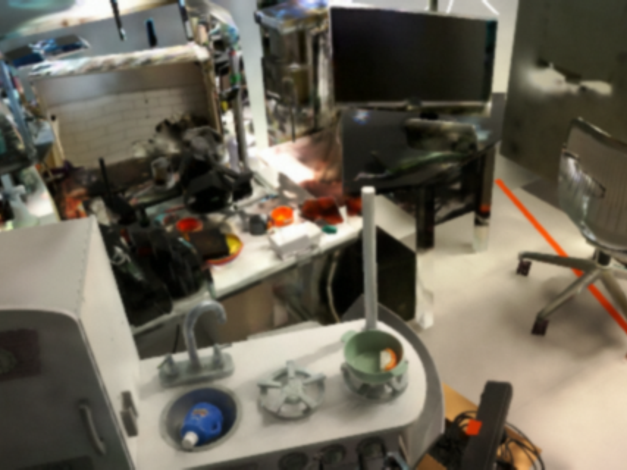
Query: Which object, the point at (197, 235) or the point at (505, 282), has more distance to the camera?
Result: The point at (505, 282)
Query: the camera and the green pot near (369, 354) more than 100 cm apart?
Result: Yes
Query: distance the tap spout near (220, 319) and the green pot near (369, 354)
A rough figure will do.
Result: 31 cm
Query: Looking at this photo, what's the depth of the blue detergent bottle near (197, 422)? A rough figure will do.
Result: 123 cm
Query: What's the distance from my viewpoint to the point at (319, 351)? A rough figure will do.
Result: 139 cm
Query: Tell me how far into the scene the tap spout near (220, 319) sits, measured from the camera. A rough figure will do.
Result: 134 cm
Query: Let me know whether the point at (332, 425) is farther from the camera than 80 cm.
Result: Yes
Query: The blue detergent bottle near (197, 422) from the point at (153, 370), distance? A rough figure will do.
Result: 20 cm
